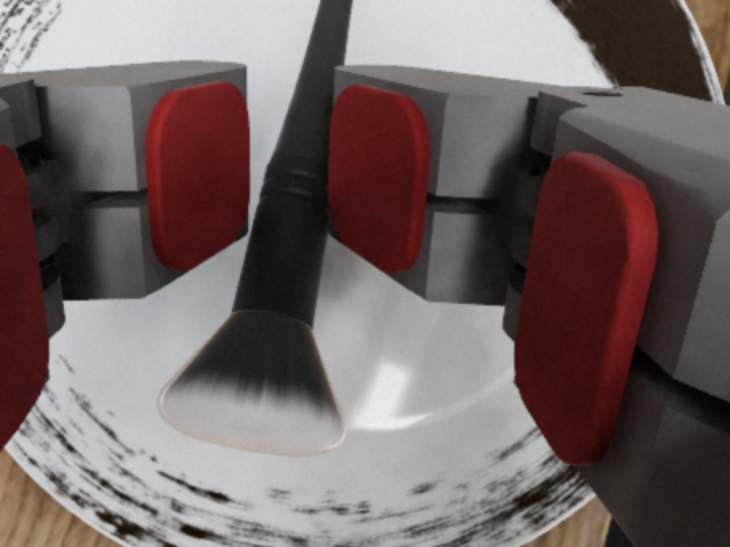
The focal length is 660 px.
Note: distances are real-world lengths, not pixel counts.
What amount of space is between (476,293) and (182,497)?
0.135m

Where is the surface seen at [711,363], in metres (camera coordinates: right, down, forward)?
(0.027, 0.007, 0.054)

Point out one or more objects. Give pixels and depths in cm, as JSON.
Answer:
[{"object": "black makeup brush", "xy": [270, 374], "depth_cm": 11.7}]

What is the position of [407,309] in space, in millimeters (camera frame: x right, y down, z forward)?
(14, 12, 220)

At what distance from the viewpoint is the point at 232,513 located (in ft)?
0.660

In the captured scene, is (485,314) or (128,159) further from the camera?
(485,314)

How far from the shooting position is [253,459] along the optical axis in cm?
20.9

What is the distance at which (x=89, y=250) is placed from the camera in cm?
10.1

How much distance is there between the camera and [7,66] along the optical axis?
0.710ft

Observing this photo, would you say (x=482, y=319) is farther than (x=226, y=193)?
Yes

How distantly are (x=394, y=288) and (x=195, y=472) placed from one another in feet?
0.288

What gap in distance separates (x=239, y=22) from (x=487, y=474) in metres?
0.174

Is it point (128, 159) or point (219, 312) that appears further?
point (219, 312)

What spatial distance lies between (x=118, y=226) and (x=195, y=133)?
0.020 metres

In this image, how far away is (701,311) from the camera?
5.4 cm

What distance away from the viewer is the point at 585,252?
0.066 meters

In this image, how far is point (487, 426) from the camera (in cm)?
21.4

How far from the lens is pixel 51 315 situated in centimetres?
9.5
